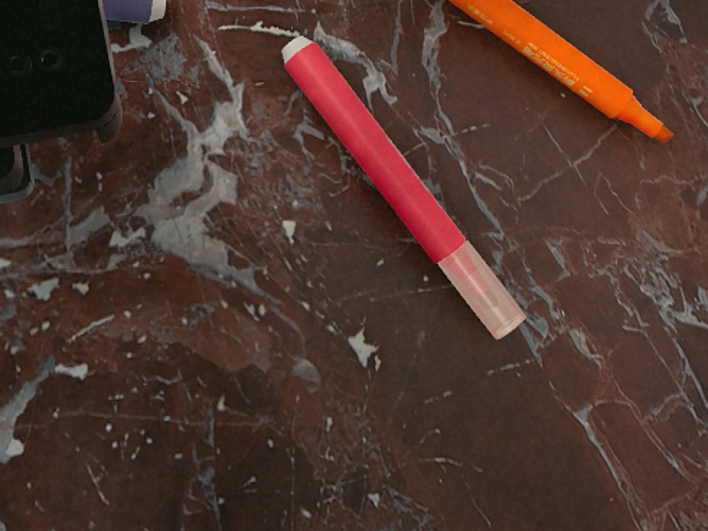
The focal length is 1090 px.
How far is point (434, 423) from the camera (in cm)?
39.0
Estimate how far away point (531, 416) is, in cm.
40.6
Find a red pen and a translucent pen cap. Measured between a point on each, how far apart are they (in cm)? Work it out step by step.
Red pen: pixel (416, 207), depth ≈ 40.1 cm
Translucent pen cap: pixel (476, 290), depth ≈ 39.9 cm
Difference across the image ≈ 3.8 cm
Depth difference = 40.1 - 39.9 = 0.2 cm
Distance = sqrt(difference across the image^2 + depth difference^2) = sqrt(3.8^2 + 0.2^2) = 3.8 cm
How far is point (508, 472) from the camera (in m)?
0.395
